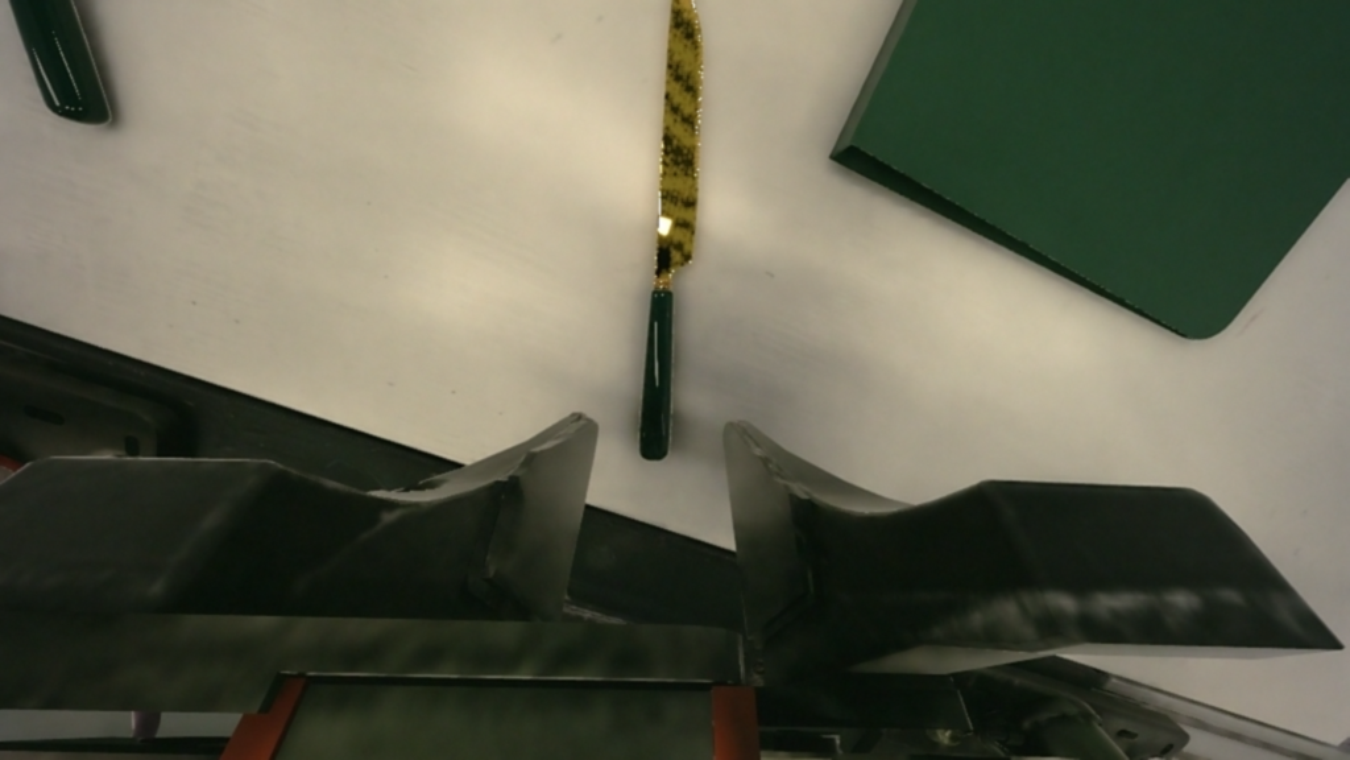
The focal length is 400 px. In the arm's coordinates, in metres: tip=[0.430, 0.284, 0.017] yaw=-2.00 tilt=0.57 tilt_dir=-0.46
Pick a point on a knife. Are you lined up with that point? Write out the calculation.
Knife: pixel (680, 148)
Going straight down, the gripper lands at: (661, 379)
Gap right in the image ≈ 0.005 m
Gap up in the image ≈ 0.097 m
Image right, in the arm's axes = (cos(yaw), sin(yaw)) = (cos(-2.00), sin(-2.00)) = (-0.416, -0.909)
Image up, in the arm's axes = (-sin(yaw), cos(yaw)) = (0.909, -0.416)
Move = gap right × image right + gap up × image up = 0.005 × (-0.416, -0.909) + 0.097 × (0.909, -0.416) = (0.086, -0.045) m
New position = tip + move = (0.430, 0.284) + (0.086, -0.045) = (0.516, 0.239) m
Distance to move = √(0.086² + (-0.045)²) = 0.097 m
Lined up (within 0.02 m)? 0.097 ≥ 0.02, so no
